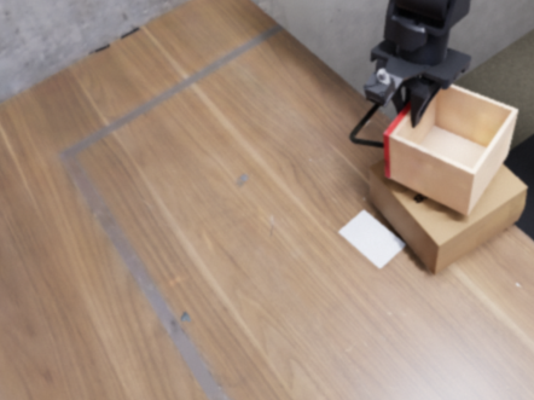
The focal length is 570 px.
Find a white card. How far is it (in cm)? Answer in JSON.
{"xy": [387, 244], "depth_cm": 82.8}
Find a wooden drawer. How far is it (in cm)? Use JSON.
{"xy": [465, 141], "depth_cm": 77.7}
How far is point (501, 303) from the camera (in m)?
0.76
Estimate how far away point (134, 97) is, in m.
1.09
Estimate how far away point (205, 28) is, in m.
1.19
